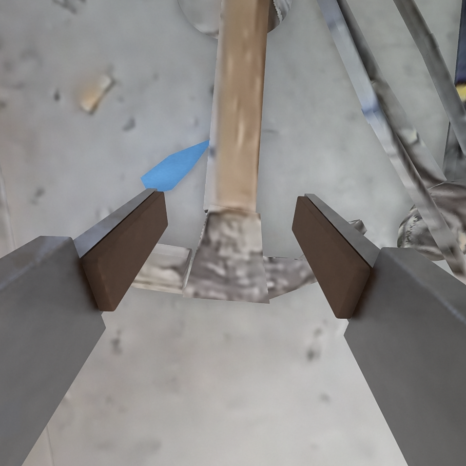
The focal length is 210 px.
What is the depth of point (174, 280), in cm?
10.0
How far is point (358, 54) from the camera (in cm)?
10.2
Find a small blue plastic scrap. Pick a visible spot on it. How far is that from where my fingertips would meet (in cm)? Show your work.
Where the fingertips would meet: pixel (230, 210), depth ≈ 8.7 cm
Small blue plastic scrap: pixel (159, 179), depth ≈ 12.9 cm
Forward = object depth - fingertip depth = 12.9 - 8.7 = 4.2 cm
Right of the fingertips ≈ -4.4 cm
Down from the fingertips ≈ -2.3 cm
Total distance = √(forward² + right² + down²) = √(4.2² + (-4.4)² + (-2.3)²) = 6.5 cm
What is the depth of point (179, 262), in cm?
10.1
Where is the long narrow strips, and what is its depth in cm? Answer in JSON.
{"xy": [353, 65], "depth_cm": 10.2}
